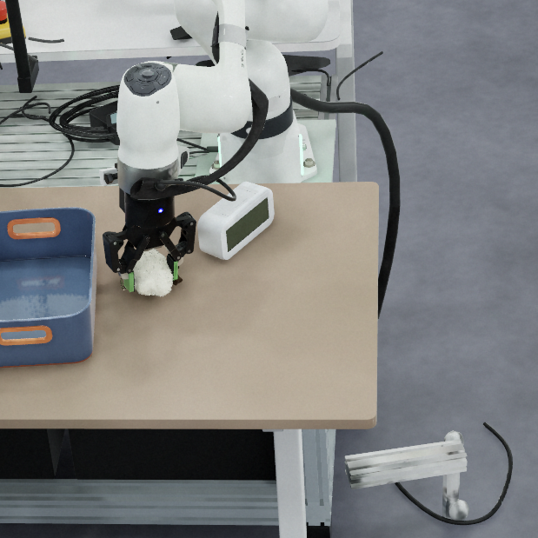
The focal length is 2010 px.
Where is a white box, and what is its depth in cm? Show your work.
Pixel: (218, 223)
Opposite edges: (200, 249), (271, 190)
Apparent size = √((271 - 200)² + (249 - 190)²) = 92 px
Actual size ≈ 14.6 cm
Distance = focal length · actual size / apparent size = 2010 · 14.6 / 92 = 319.0 cm
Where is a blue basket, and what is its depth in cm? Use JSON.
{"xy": [36, 301], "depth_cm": 305.4}
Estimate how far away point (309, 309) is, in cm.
298.9
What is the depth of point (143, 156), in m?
2.875
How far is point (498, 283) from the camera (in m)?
4.479
